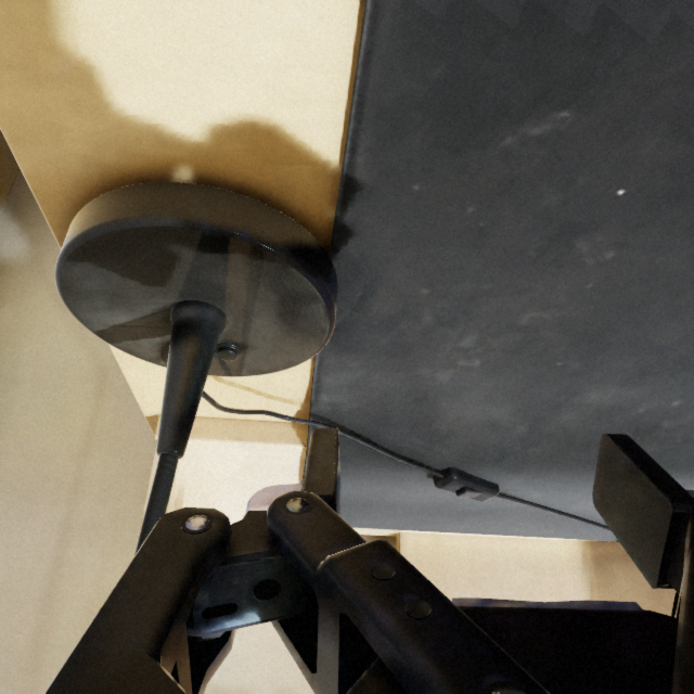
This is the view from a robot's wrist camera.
1. Which has the larger distance to the camera, the black gooseneck desk lamp at 139,268 or the inline switch at 480,488? Format: JSON
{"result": "inline switch"}
2. How far away does the surface at 655,476 sit from the point where this was shot (inches)? Format: JSON
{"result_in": 5.3}
3. The surface at 90,519 is how far from the camera (inches)? Format: JSON
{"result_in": 25.5}
4. the camera and the surface at 683,38 more than 10 inches apart? Format: JSON
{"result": false}
5. What depth does the camera see the surface at 211,222 at (inches)? Format: JSON
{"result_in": 8.4}
6. Depth comparison between the surface at 264,189 and the surface at 54,668: which is farther? Format: JSON
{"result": "surface at 54,668"}
7. What's the range from the camera to the surface at 448,162 (inches)? Format: JSON
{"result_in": 8.2}
8. If you stretched a string from the black gooseneck desk lamp at 139,268 straight to the inline switch at 480,488, how long would it be (inches)? Format: JSON
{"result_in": 11.9}
